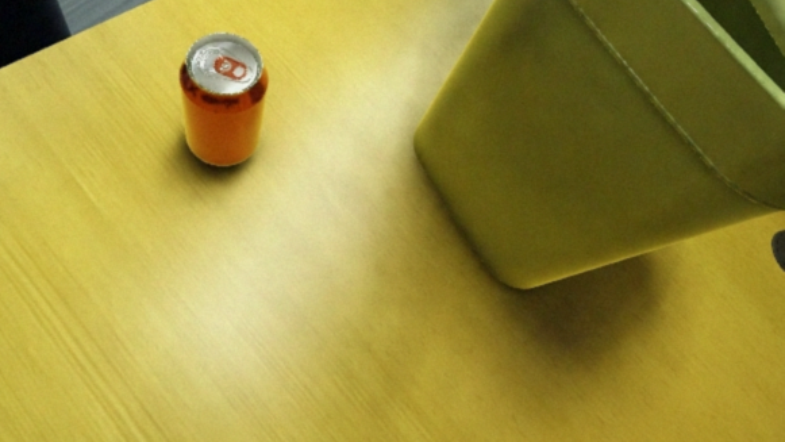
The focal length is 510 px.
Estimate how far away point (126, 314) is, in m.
0.380
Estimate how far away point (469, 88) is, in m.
0.388
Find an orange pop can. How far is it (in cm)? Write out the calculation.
Pixel: (229, 138)
Edges: (182, 103), (266, 94)
Apparent span = √((266 - 182)² + (103 - 94)²) = 84 px
Physical span ≈ 6.3 cm
Depth = focal length · physical span / apparent span = 510 · 6.3 / 84 = 38.2 cm
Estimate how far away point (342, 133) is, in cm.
49.3
